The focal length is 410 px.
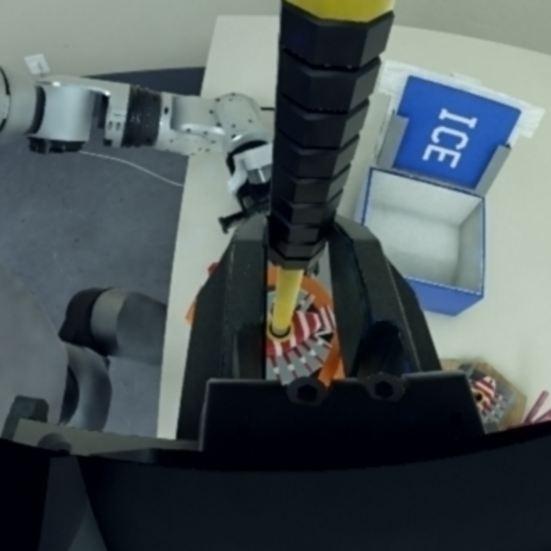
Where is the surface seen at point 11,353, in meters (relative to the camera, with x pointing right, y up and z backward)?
(-0.177, -0.058, -0.234)

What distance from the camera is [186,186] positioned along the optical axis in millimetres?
466

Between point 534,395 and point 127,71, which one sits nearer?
point 534,395

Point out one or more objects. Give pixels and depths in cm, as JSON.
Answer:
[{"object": "cool box", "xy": [389, 201], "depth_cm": 44.4}, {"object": "flat blue ice panel", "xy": [469, 140], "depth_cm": 33.9}]

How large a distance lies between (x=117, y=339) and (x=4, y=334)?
0.266 metres

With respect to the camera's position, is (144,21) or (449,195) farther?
(144,21)

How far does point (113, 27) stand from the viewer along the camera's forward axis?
1.091 m

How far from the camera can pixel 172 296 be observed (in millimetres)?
420

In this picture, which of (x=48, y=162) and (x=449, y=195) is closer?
(x=449, y=195)

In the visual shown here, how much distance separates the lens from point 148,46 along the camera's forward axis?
1188 mm

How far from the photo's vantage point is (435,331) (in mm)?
413

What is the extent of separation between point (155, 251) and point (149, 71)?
25.67 inches

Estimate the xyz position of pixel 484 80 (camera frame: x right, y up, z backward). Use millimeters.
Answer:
(346, 310, -552)

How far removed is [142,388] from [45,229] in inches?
26.75

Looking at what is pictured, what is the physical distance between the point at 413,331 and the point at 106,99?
364 millimetres

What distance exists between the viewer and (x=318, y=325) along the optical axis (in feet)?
0.770

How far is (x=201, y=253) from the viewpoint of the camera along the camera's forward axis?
0.438 m

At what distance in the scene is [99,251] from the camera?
4.219 feet
